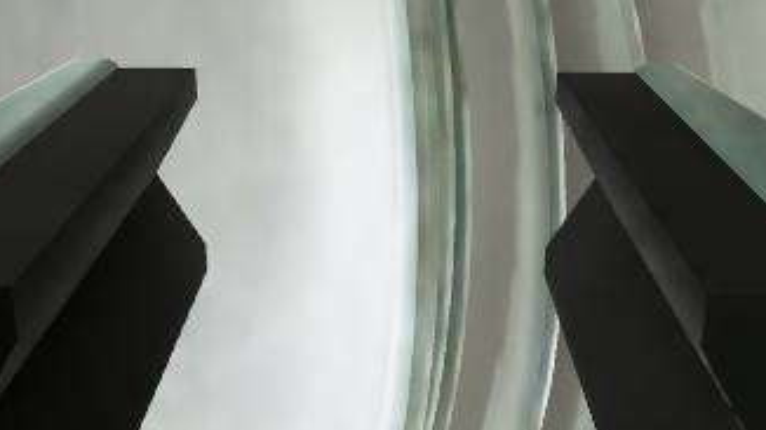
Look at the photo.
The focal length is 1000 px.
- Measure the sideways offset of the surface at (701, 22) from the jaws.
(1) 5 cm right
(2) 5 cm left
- 1
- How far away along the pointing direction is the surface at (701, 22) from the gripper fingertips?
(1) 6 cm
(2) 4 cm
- 1
